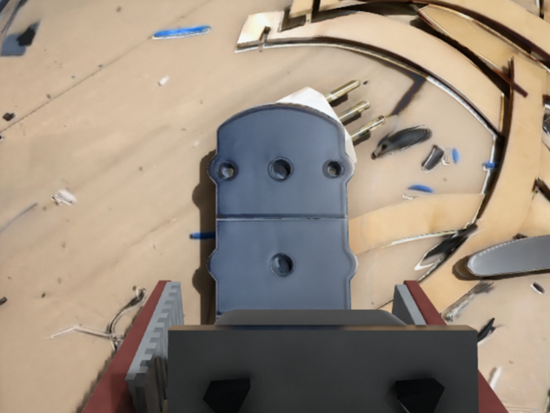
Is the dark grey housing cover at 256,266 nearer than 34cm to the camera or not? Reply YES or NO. YES
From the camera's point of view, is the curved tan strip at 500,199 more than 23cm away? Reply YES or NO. NO
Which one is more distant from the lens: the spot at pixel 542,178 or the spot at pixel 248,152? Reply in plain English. The spot at pixel 542,178 is more distant.
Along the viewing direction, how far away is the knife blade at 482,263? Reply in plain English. 16.7cm from the camera.
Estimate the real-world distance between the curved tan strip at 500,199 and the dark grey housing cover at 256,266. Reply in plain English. ~10.7cm
